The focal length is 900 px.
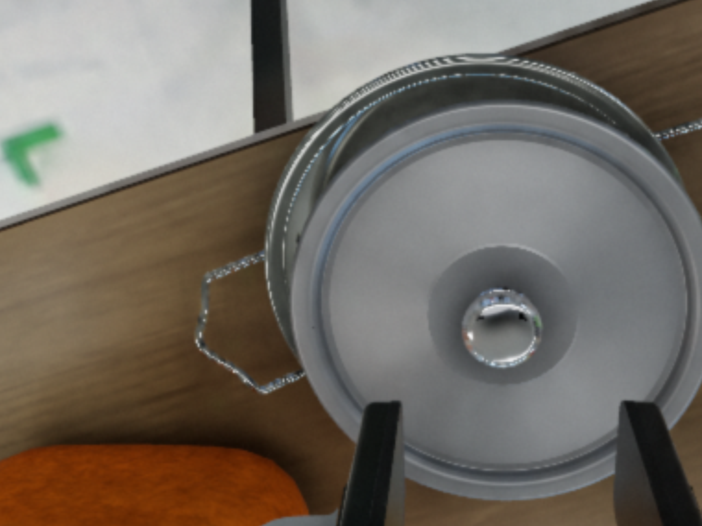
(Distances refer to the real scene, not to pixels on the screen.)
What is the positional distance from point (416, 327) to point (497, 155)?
0.145 feet

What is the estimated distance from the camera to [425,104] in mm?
222

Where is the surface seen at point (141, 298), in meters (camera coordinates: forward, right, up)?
(0.255, -0.056, -0.009)

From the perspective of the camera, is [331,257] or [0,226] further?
[0,226]

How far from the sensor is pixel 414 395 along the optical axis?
8.47 inches

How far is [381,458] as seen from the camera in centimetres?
13.3

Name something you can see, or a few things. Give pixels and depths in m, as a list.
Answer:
- silver pot [342,139]: 0.228 m
- silver lid [477,246]: 0.198 m

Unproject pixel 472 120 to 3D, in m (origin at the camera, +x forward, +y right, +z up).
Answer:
(0.190, 0.026, 0.031)

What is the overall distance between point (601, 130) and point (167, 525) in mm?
140

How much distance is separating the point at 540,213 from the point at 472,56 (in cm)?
3.8

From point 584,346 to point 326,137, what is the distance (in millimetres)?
75

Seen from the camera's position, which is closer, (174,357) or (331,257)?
(331,257)

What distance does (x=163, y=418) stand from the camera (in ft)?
0.883

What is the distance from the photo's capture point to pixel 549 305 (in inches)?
7.85

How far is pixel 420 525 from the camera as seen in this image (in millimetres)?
272

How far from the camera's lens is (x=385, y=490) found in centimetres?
12.6

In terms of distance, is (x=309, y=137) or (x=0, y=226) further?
(x=0, y=226)

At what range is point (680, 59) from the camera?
0.209 meters
